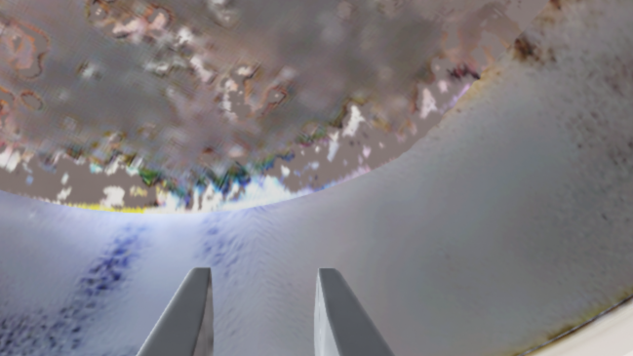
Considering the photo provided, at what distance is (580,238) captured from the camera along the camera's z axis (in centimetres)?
16.6

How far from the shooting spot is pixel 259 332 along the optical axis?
0.190m

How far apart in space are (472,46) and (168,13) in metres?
0.071

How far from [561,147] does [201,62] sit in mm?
84

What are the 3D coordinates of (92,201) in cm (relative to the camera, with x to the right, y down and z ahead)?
(-5.8, 0.6, 20.2)

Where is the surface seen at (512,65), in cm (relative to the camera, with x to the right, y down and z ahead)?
(4.4, -2.5, 18.4)

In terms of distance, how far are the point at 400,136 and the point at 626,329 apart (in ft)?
0.224

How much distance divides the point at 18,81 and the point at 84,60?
19 millimetres

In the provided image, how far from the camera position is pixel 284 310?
192 mm

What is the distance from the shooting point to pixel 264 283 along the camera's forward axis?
0.644ft

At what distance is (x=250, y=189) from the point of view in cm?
20.6

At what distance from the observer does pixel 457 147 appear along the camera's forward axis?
19.0 centimetres

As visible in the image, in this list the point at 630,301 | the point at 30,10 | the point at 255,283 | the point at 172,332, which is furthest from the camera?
the point at 255,283

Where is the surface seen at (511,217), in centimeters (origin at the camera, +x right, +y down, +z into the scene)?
(4.3, 0.9, 17.8)

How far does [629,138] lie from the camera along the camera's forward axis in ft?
0.537

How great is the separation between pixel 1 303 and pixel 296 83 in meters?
0.090

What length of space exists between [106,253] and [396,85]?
0.277 ft

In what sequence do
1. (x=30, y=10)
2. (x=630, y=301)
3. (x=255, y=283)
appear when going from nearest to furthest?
(x=630, y=301), (x=30, y=10), (x=255, y=283)

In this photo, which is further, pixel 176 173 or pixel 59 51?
pixel 176 173

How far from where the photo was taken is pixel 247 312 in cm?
19.3

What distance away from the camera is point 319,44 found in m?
0.187

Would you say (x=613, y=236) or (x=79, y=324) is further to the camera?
(x=79, y=324)

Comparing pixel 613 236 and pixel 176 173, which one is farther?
pixel 176 173
